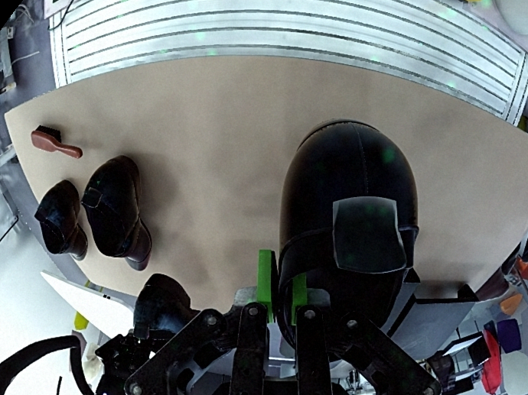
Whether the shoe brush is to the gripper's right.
nope

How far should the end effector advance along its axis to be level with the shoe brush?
6.5 in

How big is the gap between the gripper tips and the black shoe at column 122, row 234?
10.8 in

